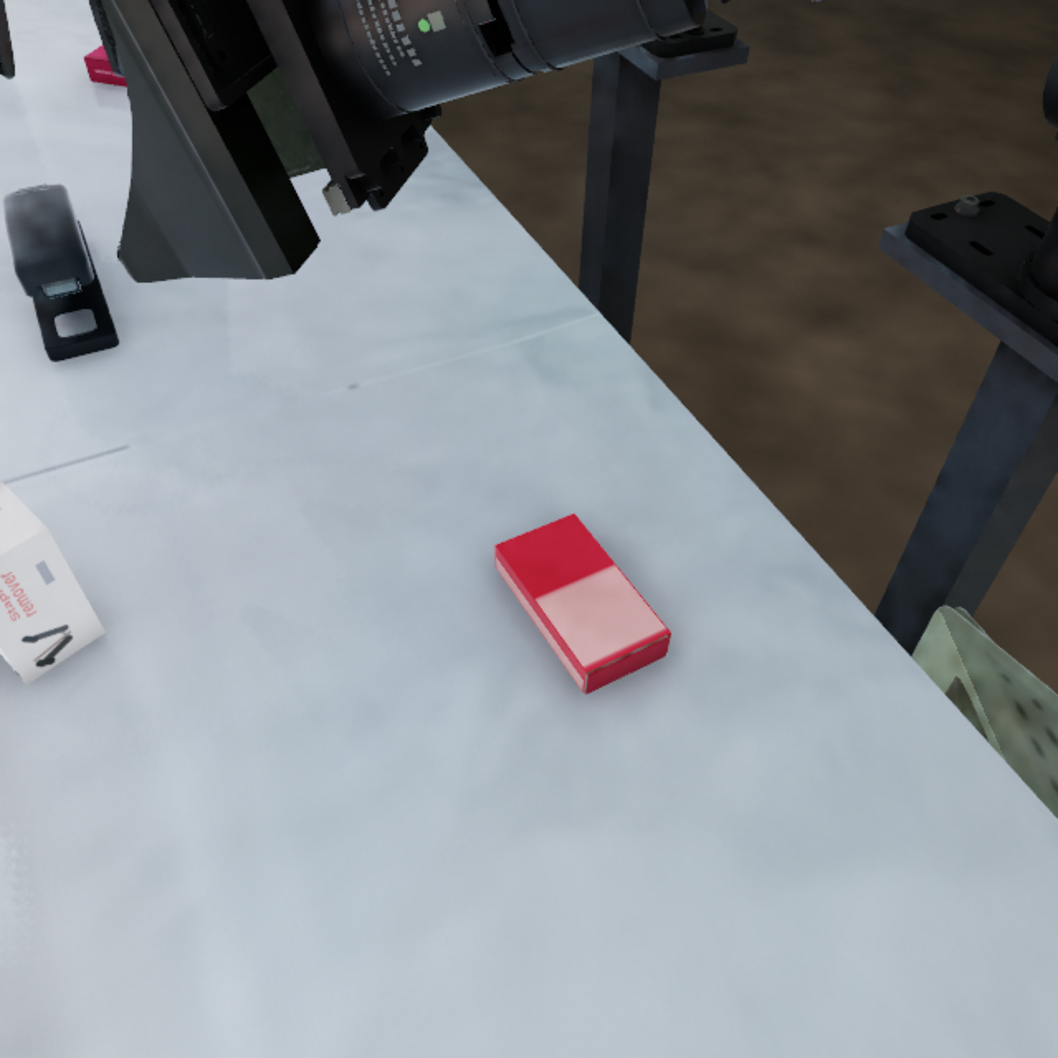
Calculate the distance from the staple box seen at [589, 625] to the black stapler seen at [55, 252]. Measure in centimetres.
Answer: Approximately 30.3 cm.
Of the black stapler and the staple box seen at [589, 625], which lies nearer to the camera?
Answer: The staple box.
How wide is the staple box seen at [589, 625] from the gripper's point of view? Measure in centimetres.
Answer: Approximately 3.8 cm.
